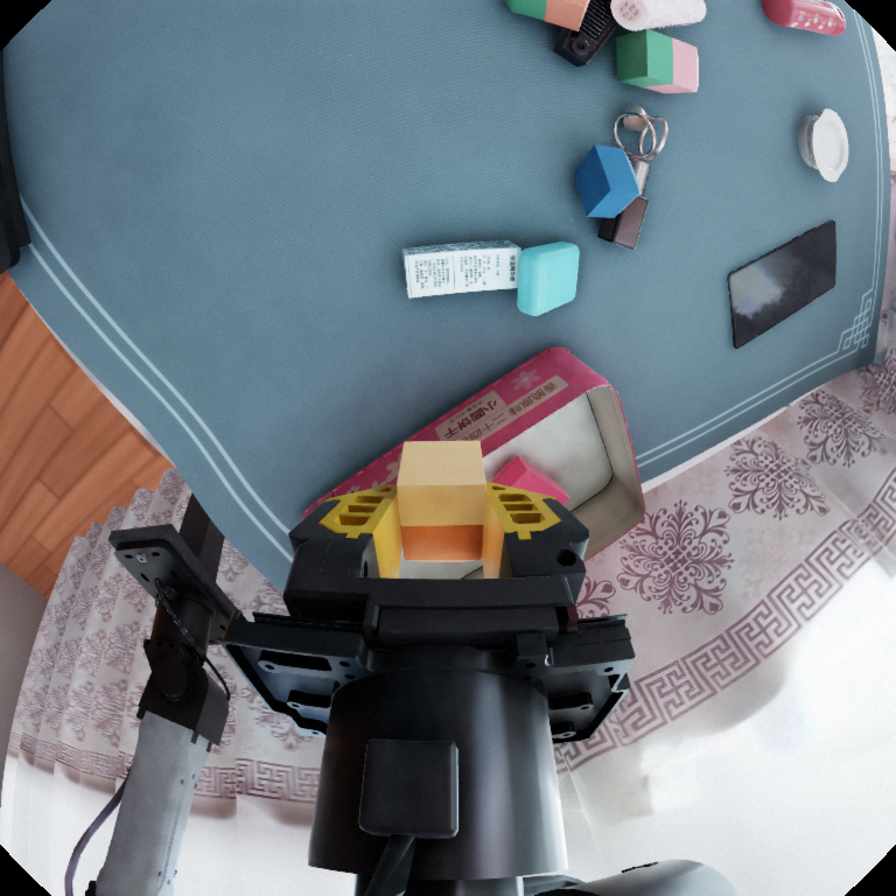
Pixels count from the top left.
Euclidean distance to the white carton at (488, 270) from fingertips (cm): 13
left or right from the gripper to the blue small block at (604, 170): right
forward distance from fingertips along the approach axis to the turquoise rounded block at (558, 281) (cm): 10
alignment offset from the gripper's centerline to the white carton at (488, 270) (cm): 3 right; 9 up
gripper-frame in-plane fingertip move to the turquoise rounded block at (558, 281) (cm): 7 right; 8 up
